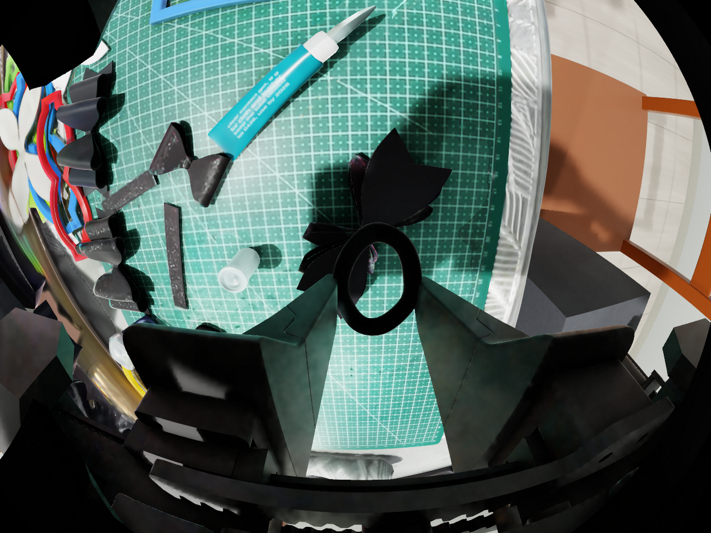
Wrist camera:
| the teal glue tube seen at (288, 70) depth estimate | 11.3 centimetres |
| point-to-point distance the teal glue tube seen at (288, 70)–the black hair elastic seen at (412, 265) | 10.8 centimetres |
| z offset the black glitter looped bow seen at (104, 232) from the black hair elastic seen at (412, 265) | 4.8 centimetres |
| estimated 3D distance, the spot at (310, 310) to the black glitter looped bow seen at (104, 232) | 18.4 centimetres |
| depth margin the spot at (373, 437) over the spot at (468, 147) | 12.0 centimetres |
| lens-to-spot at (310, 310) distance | 7.6 centimetres |
